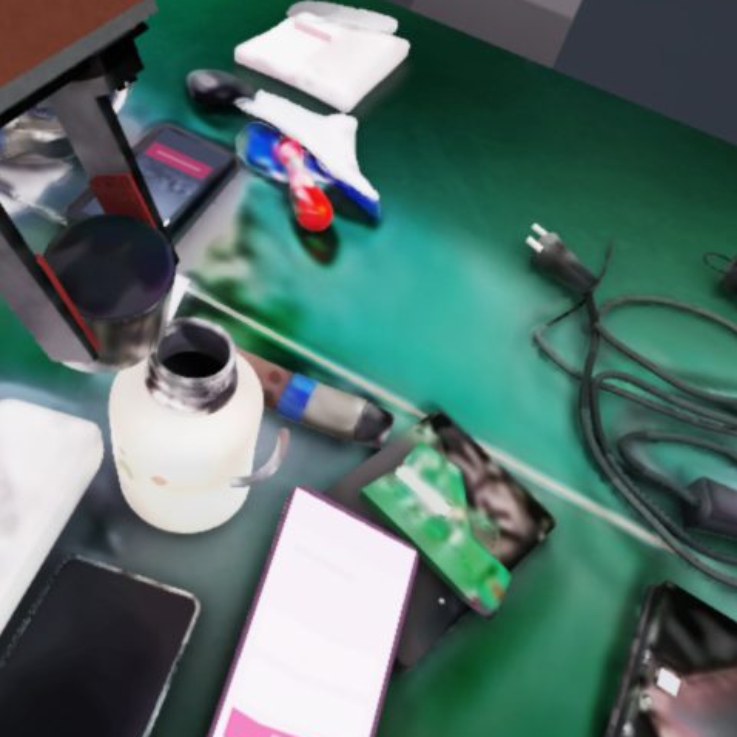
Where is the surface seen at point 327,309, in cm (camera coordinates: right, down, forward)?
(-3.3, -4.5, 50.7)

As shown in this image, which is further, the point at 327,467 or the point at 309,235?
the point at 309,235

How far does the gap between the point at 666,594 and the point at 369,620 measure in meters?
0.188

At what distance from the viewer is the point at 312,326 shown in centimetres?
49.2

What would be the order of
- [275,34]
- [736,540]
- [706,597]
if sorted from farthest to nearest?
[275,34] > [736,540] > [706,597]

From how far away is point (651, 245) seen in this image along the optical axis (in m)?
0.666

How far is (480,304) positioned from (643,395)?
14.4cm

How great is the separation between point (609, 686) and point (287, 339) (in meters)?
0.298

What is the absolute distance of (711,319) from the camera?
60.6cm

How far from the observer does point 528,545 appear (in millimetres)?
398

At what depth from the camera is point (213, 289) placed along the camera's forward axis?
493mm

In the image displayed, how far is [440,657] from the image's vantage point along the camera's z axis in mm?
355

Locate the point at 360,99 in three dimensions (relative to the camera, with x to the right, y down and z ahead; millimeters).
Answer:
(-11, -286, 714)

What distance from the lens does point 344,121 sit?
0.676 meters

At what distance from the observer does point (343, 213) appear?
23.17 inches

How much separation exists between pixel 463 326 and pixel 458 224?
0.132m

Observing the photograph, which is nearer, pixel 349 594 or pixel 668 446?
pixel 349 594
